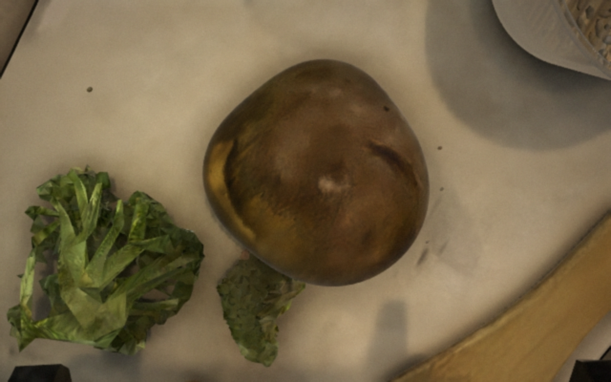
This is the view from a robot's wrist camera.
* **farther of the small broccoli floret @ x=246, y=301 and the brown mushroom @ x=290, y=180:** the small broccoli floret
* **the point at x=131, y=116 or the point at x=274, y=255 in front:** the point at x=274, y=255
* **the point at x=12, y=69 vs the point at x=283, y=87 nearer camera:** the point at x=283, y=87
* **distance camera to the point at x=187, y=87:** 18.6 centimeters
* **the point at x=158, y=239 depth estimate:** 16.7 centimeters
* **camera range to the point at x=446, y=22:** 17.9 centimeters
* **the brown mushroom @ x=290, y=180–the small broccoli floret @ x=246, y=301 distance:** 4.6 centimeters
